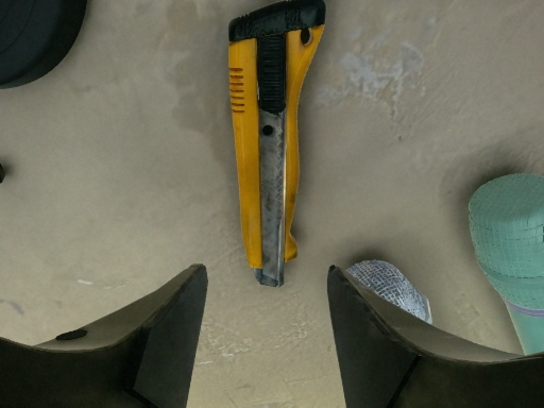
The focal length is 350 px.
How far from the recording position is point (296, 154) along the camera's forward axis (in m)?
0.166

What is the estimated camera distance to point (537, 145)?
17.7 centimetres

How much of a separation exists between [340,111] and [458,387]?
5.37 inches

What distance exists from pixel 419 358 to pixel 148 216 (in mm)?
163

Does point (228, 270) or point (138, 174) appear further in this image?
point (228, 270)

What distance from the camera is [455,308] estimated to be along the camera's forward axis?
0.741 feet

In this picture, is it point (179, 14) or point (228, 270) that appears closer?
point (179, 14)

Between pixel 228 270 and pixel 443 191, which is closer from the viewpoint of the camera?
pixel 443 191

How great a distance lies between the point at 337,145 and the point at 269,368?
0.557 ft

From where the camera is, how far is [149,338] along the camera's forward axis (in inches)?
3.14

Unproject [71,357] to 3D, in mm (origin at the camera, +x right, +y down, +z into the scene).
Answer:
(-30, 23, 53)

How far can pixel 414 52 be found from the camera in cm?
15.8

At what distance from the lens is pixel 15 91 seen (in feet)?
0.544

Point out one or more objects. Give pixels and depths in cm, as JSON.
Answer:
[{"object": "yellow utility knife", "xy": [276, 75], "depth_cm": 14.5}]

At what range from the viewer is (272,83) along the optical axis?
14.6 centimetres

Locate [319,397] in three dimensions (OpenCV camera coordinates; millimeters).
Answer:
(36, 148, 266)

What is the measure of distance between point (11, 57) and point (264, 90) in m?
0.105

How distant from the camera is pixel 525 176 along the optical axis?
0.165m
